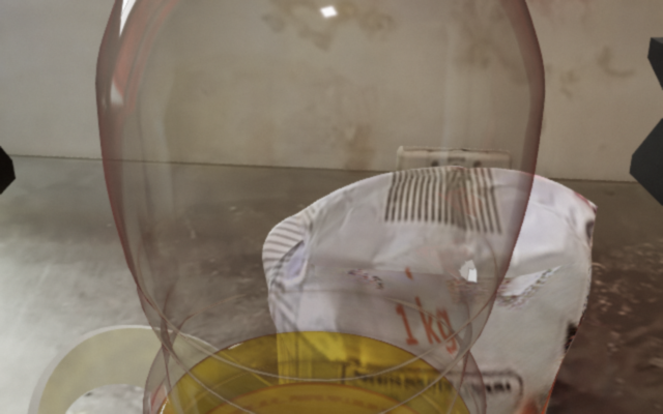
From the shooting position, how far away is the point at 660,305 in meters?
0.431

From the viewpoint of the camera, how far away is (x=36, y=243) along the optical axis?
0.471 m

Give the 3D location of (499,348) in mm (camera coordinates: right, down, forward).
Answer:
(64, 54, 302)

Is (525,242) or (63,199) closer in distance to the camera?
(525,242)

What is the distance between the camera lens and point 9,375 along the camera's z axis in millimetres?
370

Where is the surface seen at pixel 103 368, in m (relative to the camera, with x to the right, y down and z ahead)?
(-0.049, 0.035, 0.171)

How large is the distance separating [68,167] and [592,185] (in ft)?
1.204

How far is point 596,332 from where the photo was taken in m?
0.409

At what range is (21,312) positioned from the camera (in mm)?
412

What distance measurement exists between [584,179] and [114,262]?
32.6 centimetres

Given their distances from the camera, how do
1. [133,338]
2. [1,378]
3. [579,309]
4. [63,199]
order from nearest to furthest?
[133,338]
[579,309]
[1,378]
[63,199]

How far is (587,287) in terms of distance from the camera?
29.5cm

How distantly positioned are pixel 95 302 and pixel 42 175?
0.540ft

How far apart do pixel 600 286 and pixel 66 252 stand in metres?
0.306

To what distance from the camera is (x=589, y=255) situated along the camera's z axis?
0.954ft

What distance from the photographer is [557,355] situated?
31.1 cm

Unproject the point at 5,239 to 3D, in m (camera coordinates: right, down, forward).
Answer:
(-0.194, 0.019, 0.474)

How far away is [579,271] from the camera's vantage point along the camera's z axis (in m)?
0.289

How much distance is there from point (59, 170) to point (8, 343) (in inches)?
7.60

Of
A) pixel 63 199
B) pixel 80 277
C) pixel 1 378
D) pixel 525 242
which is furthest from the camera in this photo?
pixel 63 199

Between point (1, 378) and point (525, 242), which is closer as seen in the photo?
point (525, 242)

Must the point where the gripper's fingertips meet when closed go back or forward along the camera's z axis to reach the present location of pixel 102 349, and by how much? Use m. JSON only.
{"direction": "forward", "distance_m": 0.040}

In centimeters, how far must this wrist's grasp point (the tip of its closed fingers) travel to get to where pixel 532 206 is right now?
17.4

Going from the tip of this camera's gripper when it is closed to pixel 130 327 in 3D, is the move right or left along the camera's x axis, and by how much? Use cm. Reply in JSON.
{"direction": "left", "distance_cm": 4.3}

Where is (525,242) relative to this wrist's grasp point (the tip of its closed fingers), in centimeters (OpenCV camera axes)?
(6.9, 3.3, 14.7)

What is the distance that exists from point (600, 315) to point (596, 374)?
0.050 metres

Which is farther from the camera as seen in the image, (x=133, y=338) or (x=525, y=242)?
(x=525, y=242)
